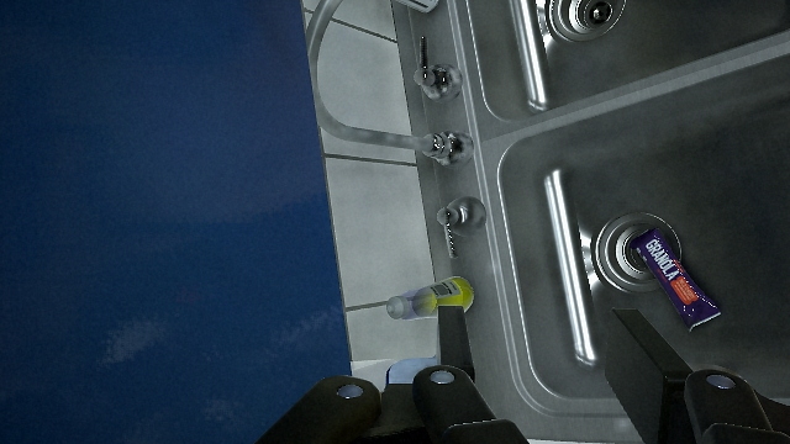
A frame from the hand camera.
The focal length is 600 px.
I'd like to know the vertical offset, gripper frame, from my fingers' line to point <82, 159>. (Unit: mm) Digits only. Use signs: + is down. -47
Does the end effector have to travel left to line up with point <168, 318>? yep
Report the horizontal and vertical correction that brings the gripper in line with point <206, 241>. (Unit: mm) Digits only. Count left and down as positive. [102, -17]
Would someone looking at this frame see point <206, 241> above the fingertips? yep
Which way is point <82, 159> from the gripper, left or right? left
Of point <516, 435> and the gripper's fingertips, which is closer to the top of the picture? the gripper's fingertips
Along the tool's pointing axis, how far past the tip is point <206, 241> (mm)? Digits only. 35
